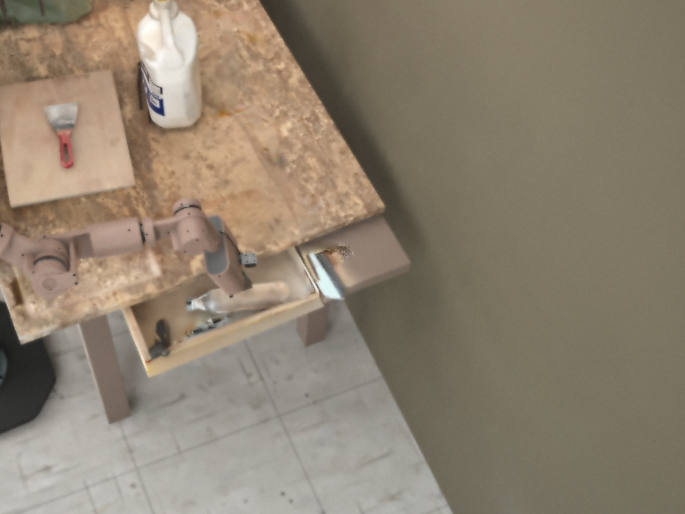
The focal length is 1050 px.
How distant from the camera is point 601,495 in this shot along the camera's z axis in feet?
6.740

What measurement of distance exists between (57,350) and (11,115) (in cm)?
91.4

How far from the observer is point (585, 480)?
6.894 feet

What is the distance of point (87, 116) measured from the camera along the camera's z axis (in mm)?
2555

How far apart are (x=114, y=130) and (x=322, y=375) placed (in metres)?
1.071

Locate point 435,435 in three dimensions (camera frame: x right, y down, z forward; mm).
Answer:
(261, 498, 2912)

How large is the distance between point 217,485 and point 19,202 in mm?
1053

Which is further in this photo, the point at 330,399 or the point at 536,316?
the point at 330,399

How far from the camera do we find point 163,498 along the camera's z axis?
296.1cm

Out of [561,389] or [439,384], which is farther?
[439,384]

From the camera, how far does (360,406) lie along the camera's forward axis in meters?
3.161

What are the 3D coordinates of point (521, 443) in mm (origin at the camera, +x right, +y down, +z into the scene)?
(403, 420, 2353)

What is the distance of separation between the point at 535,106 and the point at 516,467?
96.3 cm

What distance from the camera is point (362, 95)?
261.2cm

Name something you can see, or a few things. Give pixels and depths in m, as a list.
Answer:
- pale plywood board (27,138): 2.506 m
- red handled scraper (60,119): 2.535 m
- white jug (164,26): 2.359 m

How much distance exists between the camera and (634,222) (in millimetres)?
1643

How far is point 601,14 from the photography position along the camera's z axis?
1.554 meters

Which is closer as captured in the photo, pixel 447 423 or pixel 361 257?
pixel 361 257
